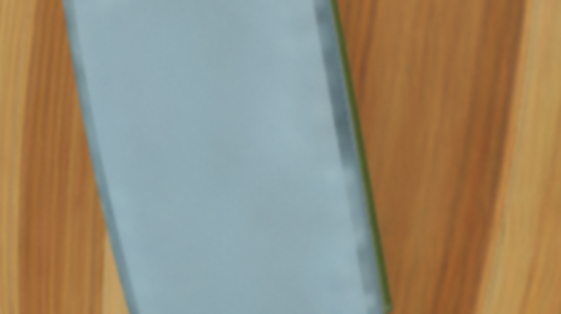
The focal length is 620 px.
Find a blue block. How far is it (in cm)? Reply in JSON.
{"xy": [243, 90], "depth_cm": 6.2}
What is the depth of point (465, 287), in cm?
18.5
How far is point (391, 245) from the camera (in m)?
0.183
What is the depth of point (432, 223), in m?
0.183
